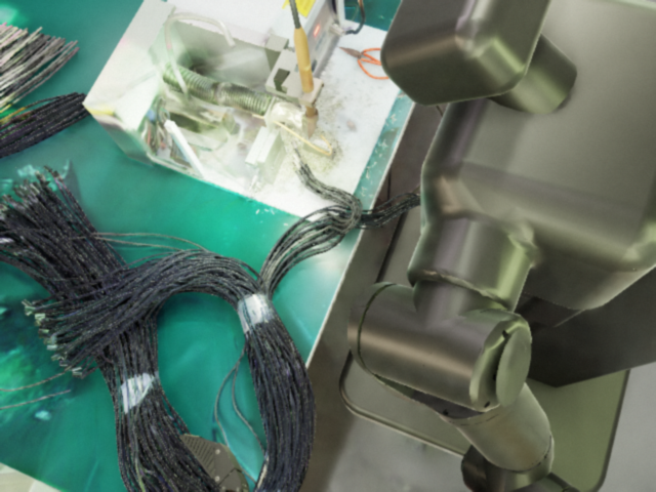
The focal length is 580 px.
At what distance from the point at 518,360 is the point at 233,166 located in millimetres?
673

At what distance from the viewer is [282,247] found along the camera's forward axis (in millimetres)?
963

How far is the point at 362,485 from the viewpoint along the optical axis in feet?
5.16

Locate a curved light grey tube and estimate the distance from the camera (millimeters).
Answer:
[227,35], 749 millimeters

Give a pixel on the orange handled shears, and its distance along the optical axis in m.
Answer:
[375, 60], 1.060 m

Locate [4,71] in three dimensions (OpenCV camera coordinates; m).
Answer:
(-0.619, -0.334, 1.104)

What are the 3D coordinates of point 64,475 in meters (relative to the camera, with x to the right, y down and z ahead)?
(-0.406, 0.352, 0.887)

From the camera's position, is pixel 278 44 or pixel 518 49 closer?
pixel 518 49

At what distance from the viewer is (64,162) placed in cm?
105.8

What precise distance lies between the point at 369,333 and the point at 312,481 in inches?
48.04

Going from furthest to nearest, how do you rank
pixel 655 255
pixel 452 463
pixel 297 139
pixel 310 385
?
pixel 452 463 > pixel 297 139 > pixel 310 385 > pixel 655 255

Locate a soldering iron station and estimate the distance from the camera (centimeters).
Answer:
(309, 90), 81.4 centimeters

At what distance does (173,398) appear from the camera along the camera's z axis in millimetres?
913

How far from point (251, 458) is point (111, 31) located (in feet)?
2.80

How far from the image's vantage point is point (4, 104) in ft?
3.57

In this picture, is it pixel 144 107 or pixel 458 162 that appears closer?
pixel 458 162

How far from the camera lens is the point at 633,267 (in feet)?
1.52

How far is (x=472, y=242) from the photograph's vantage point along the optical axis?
1.575 ft

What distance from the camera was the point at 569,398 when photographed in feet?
4.26

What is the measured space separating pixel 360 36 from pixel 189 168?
0.41 m
